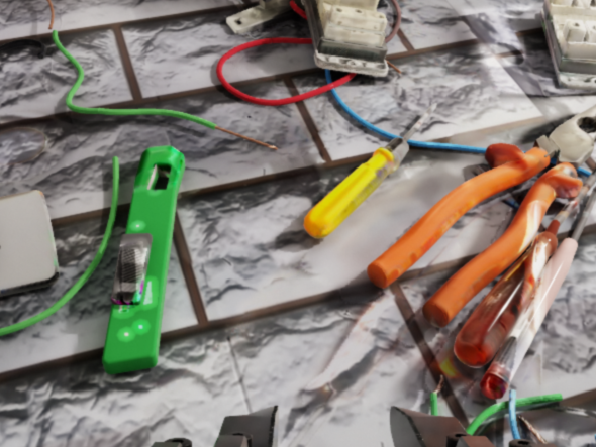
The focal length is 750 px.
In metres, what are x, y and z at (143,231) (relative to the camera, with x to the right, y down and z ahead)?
(-0.082, 0.004, 0.398)

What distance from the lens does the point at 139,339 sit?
0.353 m

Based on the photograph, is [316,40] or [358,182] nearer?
[358,182]

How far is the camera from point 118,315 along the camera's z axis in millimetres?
362

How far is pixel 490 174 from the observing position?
0.429m

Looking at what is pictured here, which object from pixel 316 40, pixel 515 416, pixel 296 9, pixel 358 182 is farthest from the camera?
pixel 296 9

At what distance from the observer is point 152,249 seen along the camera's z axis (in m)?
0.390

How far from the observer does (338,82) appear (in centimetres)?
49.5

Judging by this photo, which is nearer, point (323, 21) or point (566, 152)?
point (566, 152)

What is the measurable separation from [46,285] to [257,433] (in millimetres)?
236

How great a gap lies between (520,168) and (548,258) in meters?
0.063

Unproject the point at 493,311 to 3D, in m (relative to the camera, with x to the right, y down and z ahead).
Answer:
(0.093, 0.042, 0.358)

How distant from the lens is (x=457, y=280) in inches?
14.77

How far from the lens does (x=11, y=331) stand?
0.364 meters

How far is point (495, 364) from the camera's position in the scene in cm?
34.9

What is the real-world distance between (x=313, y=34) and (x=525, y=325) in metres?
0.251

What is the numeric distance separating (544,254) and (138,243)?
21.2 cm
